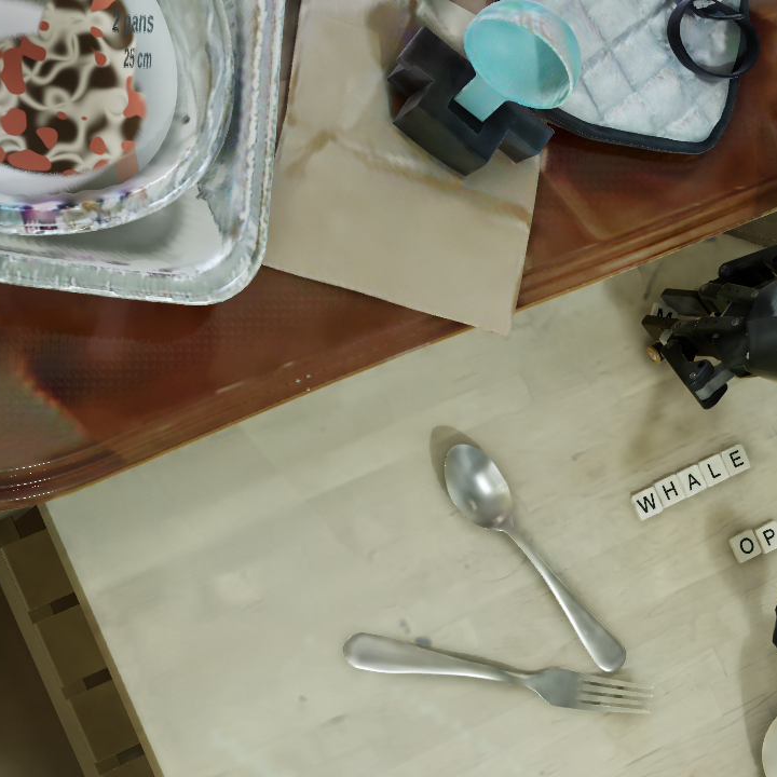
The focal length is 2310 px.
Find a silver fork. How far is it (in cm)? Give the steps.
Location: (389, 651)
Edges: (343, 646), (649, 704)
Size in the image = √((649 − 343)² + (704 − 646)²) = 311 px
Physical size ≈ 21.6 cm
Distance from the camera = focal length × physical size ÷ size in the image = 2310 × 21.6 ÷ 311 = 160.4 cm
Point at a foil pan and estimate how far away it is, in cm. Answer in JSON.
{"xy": [188, 142], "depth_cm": 134.1}
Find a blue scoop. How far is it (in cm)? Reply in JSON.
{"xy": [507, 58], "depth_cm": 138.7}
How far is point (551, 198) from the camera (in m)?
1.482
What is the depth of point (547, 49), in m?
1.380
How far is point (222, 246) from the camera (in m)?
1.335
